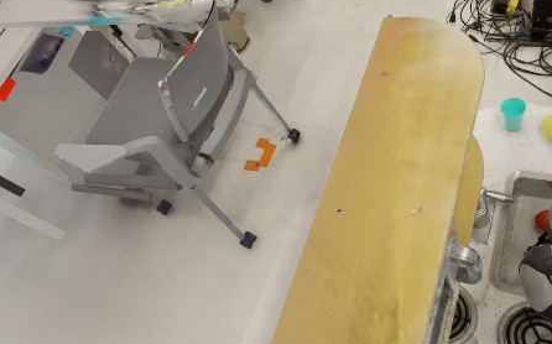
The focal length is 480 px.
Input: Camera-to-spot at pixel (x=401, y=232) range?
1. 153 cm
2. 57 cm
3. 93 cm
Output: 2
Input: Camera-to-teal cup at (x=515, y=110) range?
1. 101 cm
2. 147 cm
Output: 1
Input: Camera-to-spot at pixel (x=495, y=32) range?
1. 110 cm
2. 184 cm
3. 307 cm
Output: 2
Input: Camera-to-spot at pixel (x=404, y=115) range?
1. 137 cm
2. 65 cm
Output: 2
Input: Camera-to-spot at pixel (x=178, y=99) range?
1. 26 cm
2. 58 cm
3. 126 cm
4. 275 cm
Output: 3
